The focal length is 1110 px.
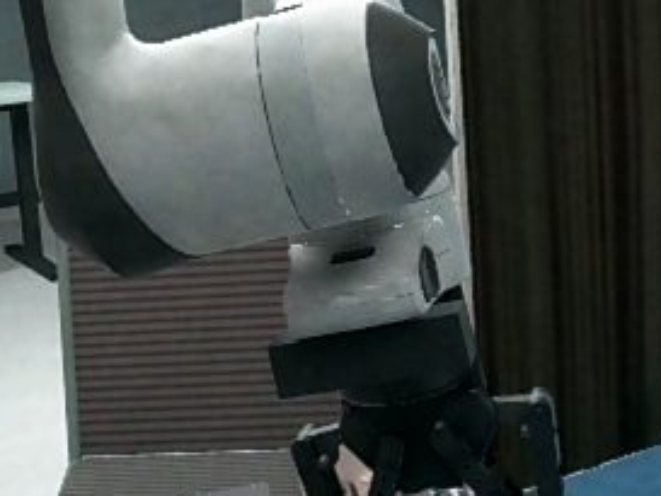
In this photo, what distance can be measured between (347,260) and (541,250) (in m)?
0.886

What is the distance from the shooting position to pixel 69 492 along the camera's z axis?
1456 millimetres

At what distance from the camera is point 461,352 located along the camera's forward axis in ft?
1.645

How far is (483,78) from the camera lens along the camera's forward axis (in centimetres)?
142.2

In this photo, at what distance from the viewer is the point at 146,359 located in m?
1.550

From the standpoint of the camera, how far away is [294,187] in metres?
0.450

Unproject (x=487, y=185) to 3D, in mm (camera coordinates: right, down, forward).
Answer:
(204, -83, 1457)

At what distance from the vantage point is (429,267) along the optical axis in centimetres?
52.5

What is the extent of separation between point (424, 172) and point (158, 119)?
0.111 m

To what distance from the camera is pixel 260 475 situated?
4.823 feet

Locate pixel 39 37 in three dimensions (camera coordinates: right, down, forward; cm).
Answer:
(-11.9, -8.6, 44.6)

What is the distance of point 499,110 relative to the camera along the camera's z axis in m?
1.399

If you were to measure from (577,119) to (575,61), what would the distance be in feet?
0.215

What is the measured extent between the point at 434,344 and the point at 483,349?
1.056 m

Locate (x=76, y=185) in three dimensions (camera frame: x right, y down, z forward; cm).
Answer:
(-10.4, -2.6, 45.1)

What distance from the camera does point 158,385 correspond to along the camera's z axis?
5.087 ft
